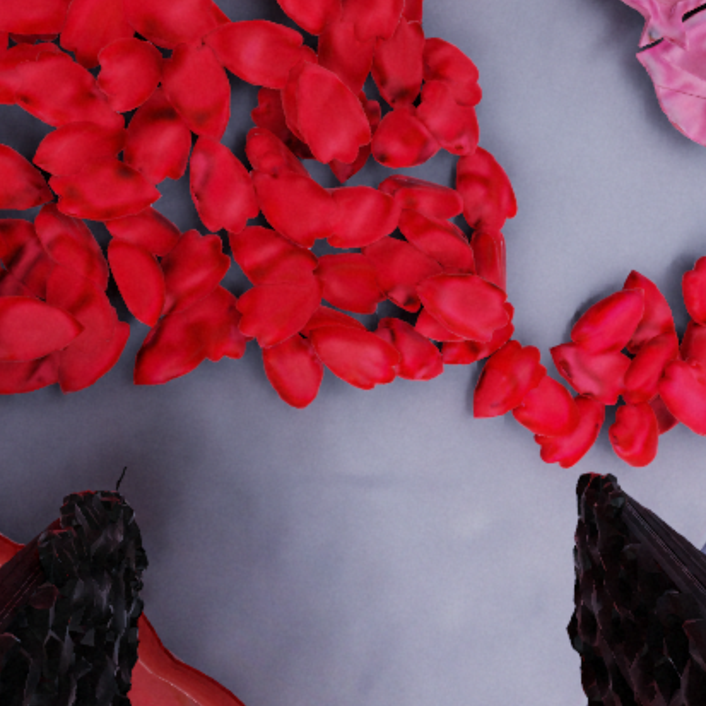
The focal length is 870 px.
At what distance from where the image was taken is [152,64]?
0.163 metres

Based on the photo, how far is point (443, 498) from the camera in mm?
203

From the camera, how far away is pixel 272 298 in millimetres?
176

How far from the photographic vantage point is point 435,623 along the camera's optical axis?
207 mm

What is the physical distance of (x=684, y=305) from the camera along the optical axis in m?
0.208

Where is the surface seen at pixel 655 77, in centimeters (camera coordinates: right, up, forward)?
(6.8, 6.2, 19.1)

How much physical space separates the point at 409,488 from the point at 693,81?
0.112 metres

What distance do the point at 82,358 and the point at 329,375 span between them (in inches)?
2.07

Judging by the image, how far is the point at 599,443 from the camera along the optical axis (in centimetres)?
20.8

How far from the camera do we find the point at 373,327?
196 millimetres

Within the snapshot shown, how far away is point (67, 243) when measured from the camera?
17.2 centimetres

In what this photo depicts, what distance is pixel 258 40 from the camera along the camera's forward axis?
168mm

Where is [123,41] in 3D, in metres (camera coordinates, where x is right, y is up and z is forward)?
(-0.043, 0.059, 0.159)

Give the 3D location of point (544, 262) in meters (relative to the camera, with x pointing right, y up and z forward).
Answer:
(0.044, 0.022, 0.201)
